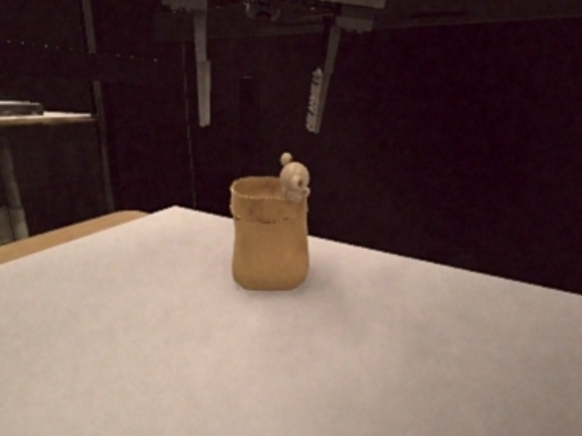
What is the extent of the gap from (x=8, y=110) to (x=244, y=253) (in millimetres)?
1258

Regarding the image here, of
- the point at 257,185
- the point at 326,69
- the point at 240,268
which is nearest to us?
the point at 326,69

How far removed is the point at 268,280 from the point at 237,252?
0.033m

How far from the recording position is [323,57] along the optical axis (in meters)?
0.267

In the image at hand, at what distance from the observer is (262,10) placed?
0.271 meters

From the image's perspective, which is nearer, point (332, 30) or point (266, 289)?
point (332, 30)

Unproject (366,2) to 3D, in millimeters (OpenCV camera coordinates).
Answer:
(49, -139, 235)

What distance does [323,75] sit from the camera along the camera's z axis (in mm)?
268

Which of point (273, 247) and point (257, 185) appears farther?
point (257, 185)

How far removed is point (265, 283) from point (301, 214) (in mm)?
60

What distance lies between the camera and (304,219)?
0.944 feet

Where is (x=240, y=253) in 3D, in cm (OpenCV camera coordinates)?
(-4.0, 2.8, 28.2)

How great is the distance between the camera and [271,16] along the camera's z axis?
0.280 m

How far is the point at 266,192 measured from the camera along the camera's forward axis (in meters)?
0.338

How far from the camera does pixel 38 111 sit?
121.4cm

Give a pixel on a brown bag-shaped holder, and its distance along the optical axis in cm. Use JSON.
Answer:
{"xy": [273, 268], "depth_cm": 28.1}

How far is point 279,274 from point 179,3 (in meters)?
0.193

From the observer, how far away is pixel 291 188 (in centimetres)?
26.8
